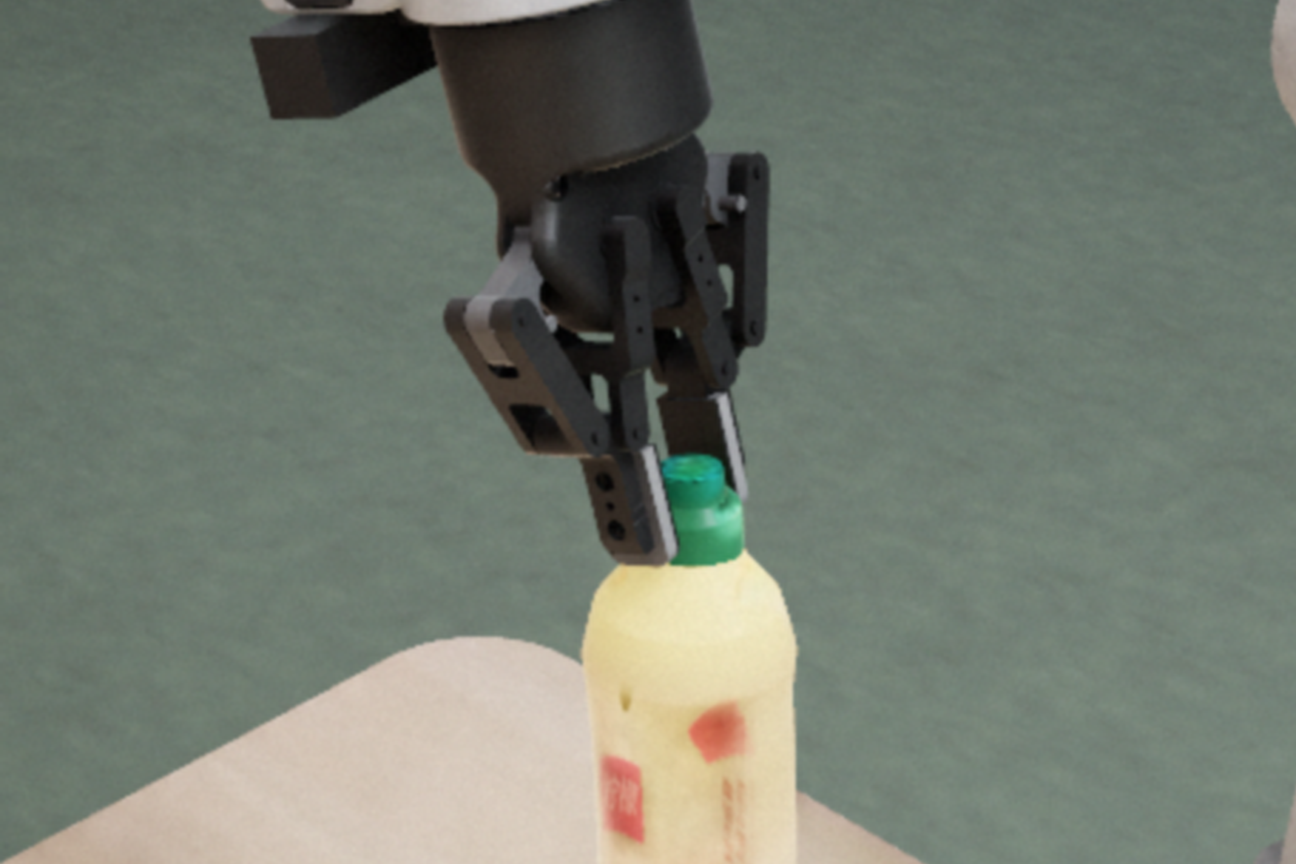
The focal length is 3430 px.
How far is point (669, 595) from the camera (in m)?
1.02
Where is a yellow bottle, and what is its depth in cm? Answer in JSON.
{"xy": [714, 828], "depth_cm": 104.2}
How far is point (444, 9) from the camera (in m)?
0.94
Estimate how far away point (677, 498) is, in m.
1.02
